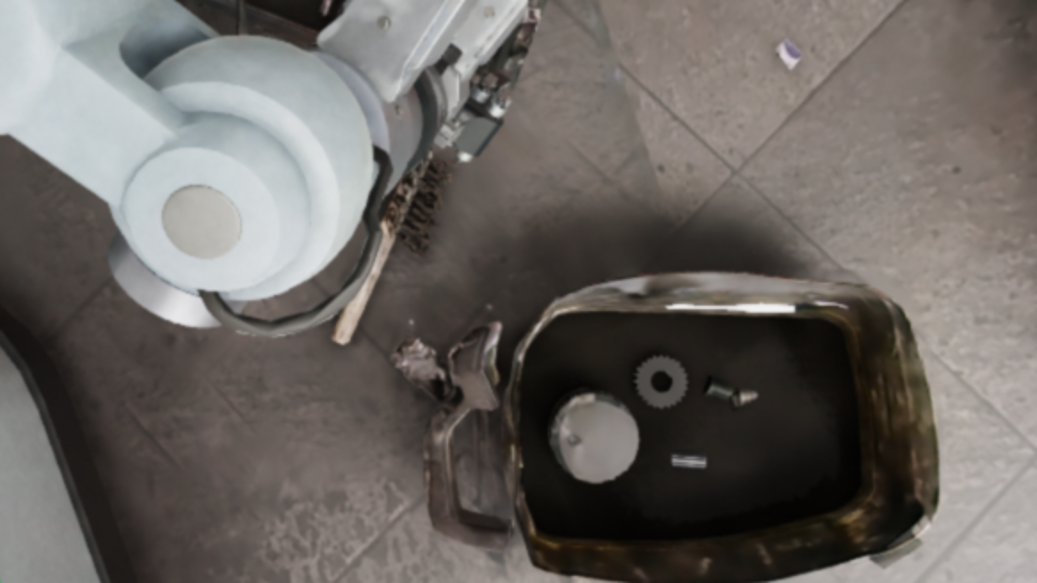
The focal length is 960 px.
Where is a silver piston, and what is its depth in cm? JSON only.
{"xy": [600, 434], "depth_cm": 68.4}
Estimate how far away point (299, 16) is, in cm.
79.5
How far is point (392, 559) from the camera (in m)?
0.736
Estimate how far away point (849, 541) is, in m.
0.644
